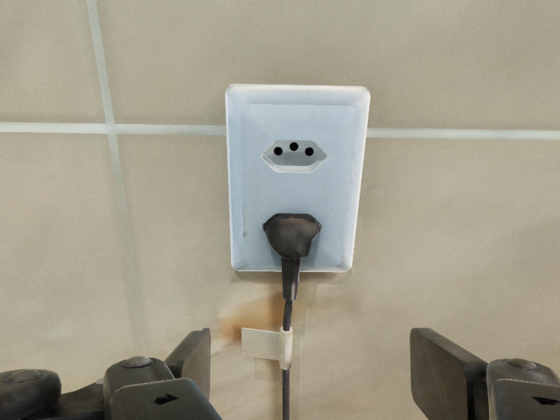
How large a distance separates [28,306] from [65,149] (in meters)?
0.13

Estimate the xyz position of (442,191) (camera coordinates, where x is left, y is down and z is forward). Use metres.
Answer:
(-0.104, -0.012, 0.254)

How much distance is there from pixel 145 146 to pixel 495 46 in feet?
0.68

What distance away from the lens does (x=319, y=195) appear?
0.24 meters

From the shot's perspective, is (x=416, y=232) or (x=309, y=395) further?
(x=309, y=395)

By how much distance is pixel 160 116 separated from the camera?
233 millimetres

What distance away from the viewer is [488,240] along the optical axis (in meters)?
0.27

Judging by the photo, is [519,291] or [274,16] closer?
[274,16]

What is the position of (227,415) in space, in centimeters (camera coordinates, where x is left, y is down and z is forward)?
(4.5, 17.6, 33.8)

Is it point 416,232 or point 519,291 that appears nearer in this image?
point 416,232

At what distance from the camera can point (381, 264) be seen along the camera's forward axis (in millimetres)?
277

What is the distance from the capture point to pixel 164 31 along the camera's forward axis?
21.4 centimetres

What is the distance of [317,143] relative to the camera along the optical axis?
8.96 inches

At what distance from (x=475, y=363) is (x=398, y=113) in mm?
176

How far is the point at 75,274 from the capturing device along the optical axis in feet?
0.91

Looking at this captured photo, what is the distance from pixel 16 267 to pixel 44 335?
61mm

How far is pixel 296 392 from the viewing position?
32.8cm
